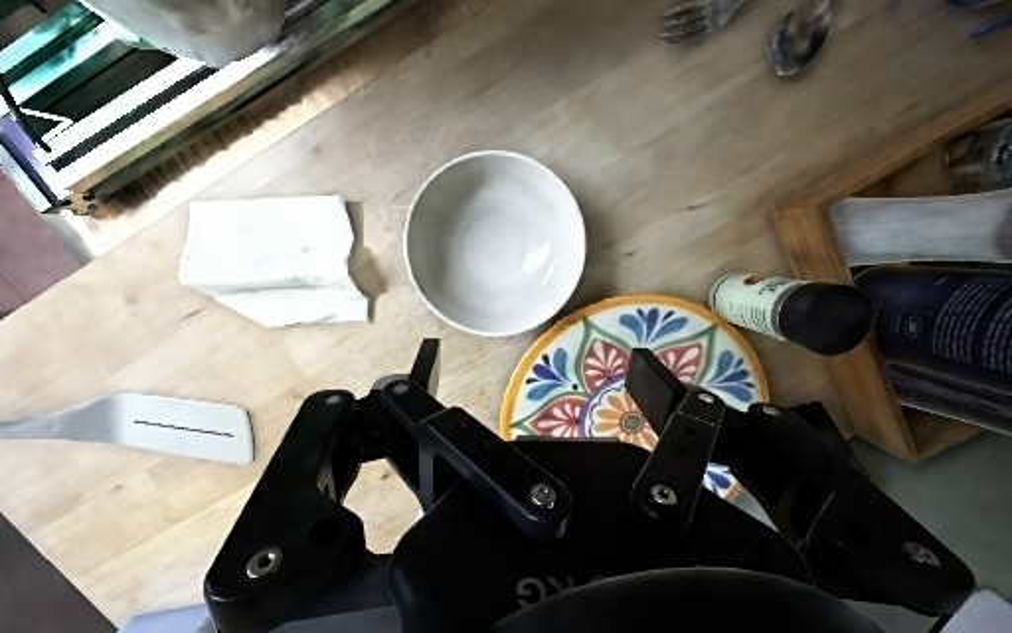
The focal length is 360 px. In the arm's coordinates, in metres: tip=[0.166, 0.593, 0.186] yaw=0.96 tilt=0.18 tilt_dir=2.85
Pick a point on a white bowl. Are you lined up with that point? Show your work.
White bowl: pixel (514, 214)
Where the gripper would land: (517, 300)
Error right in the image ≈ -0.006 m
Error up in the image ≈ 0.077 m
Image right, in the arm's axes = (cos(yaw), sin(yaw)) = (cos(0.96), sin(0.96)) = (0.574, 0.819)
Image up, in the arm's axes = (-sin(yaw), cos(yaw)) = (-0.819, 0.574)
Move = error right × image right + error up × image up = -0.006 × (0.574, 0.819) + 0.077 × (-0.819, 0.574) = (-0.067, 0.039) m
Goal = tip + move = (0.166, 0.593) + (-0.067, 0.039) = (0.099, 0.632) m
Length of the move = √((-0.067)² + 0.039²) = 0.078 m
Lined up (within 0.02 m)? 0.078 ≥ 0.02, so no
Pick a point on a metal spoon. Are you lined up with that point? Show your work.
Metal spoon: pixel (797, 50)
Where the gripper would land: (517, 300)
Error right in the image ≈ 0.224 m
Error up in the image ≈ 0.225 m
Image right, in the arm's axes = (cos(yaw), sin(yaw)) = (cos(0.96), sin(0.96)) = (0.574, 0.819)
Image up, in the arm's axes = (-sin(yaw), cos(yaw)) = (-0.819, 0.574)
Move = error right × image right + error up × image up = 0.224 × (0.574, 0.819) + 0.225 × (-0.819, 0.574) = (-0.056, 0.313) m
Goal = tip + move = (0.166, 0.593) + (-0.056, 0.313) = (0.110, 0.906) m
Length of the move = √((-0.056)² + 0.313²) = 0.318 m
Lined up (within 0.02 m)? 0.318 ≥ 0.02, so no
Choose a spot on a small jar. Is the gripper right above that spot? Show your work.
Small jar: pixel (750, 301)
Where the gripper would land: (517, 300)
Error right in the image ≈ 0.186 m
Error up in the image ≈ 0.017 m
Image right, in the arm's axes = (cos(yaw), sin(yaw)) = (cos(0.96), sin(0.96)) = (0.574, 0.819)
Image up, in the arm's axes = (-sin(yaw), cos(yaw)) = (-0.819, 0.574)
Move = error right × image right + error up × image up = 0.186 × (0.574, 0.819) + 0.017 × (-0.819, 0.574) = (0.093, 0.162) m
Goal = tip + move = (0.166, 0.593) + (0.093, 0.162) = (0.259, 0.755) m
Length of the move = √(0.093² + 0.162²) = 0.187 m
Lined up (within 0.02 m)? 0.187 ≥ 0.02, so no
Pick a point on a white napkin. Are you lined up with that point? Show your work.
White napkin: pixel (246, 256)
Where the gripper would land: (517, 300)
Error right in the image ≈ -0.236 m
Error up in the image ≈ 0.027 m
Image right, in the arm's axes = (cos(yaw), sin(yaw)) = (cos(0.96), sin(0.96)) = (0.574, 0.819)
Image up, in the arm's axes = (-sin(yaw), cos(yaw)) = (-0.819, 0.574)
Move = error right × image right + error up × image up = -0.236 × (0.574, 0.819) + 0.027 × (-0.819, 0.574) = (-0.158, -0.178) m
Goal = tip + move = (0.166, 0.593) + (-0.158, -0.178) = (0.008, 0.415) m
Length of the move = √((-0.158)² + (-0.178)²) = 0.238 m
Lined up (within 0.02 m)? 0.238 ≥ 0.02, so no
